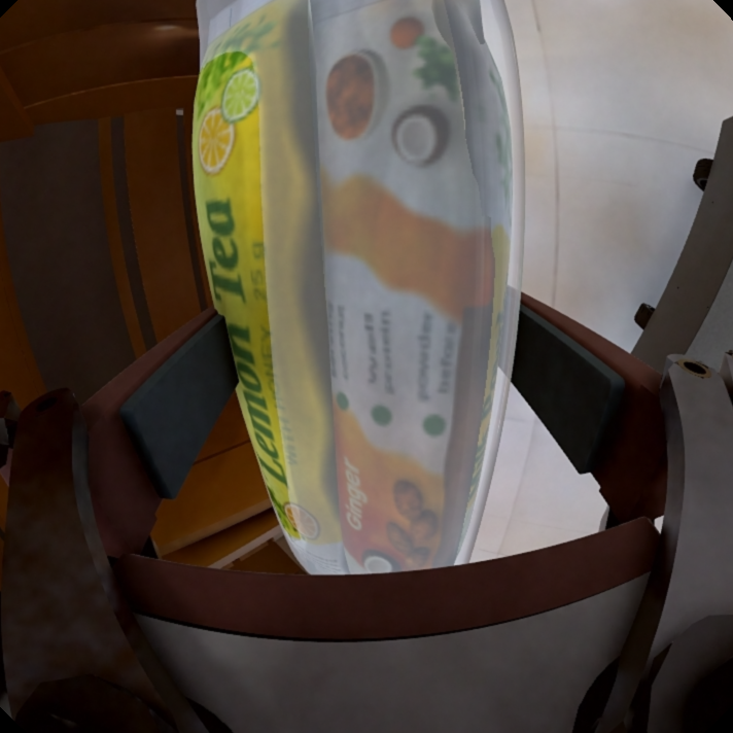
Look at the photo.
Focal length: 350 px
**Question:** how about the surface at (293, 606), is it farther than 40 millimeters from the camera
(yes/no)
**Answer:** no

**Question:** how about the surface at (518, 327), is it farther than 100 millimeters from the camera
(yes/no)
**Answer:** no

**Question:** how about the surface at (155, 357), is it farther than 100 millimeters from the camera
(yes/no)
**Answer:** no

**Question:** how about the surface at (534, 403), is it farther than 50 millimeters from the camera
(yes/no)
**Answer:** yes

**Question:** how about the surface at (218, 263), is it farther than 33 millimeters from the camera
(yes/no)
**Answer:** yes

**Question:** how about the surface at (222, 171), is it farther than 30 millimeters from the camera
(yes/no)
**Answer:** yes

